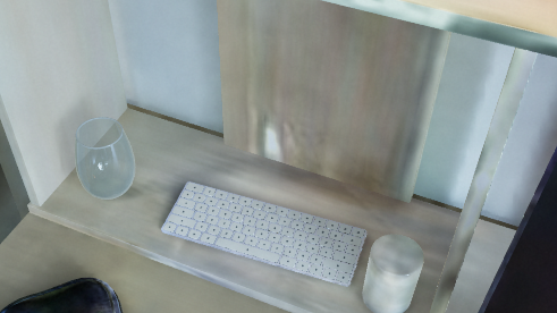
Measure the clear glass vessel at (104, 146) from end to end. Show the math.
Physical span ≈ 11.9 cm
Edge pixels: (104, 116), (104, 199)
Apparent span = 199 − 116 = 83 px
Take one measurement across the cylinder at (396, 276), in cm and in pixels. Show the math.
Physical span ≈ 6.2 cm
Edge pixels: (367, 267), (416, 283)
Apparent span = √((416 − 367)² + (283 − 267)²) = 52 px
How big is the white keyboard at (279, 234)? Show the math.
Physical span ≈ 27.6 cm
Edge pixels: (174, 204), (358, 258)
Apparent span = √((358 − 174)² + (258 − 204)²) = 192 px
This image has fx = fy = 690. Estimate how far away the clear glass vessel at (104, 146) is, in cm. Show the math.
Depth = focal length × physical span ÷ apparent span = 690 × 11.9 ÷ 83 = 98.9 cm
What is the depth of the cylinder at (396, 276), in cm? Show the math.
Depth = focal length × physical span ÷ apparent span = 690 × 6.2 ÷ 52 = 82.3 cm
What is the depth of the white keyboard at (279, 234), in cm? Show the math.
Depth = focal length × physical span ÷ apparent span = 690 × 27.6 ÷ 192 = 99.2 cm
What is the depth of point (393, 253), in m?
0.844
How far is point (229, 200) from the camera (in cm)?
101.4
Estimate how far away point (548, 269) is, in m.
0.595
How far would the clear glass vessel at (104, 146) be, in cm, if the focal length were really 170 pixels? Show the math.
Depth = focal length × physical span ÷ apparent span = 170 × 11.9 ÷ 83 = 24.4 cm
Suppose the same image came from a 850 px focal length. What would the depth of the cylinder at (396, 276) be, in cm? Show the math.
Depth = focal length × physical span ÷ apparent span = 850 × 6.2 ÷ 52 = 101.3 cm
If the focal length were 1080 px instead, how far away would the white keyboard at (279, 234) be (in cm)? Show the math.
Depth = focal length × physical span ÷ apparent span = 1080 × 27.6 ÷ 192 = 155.2 cm
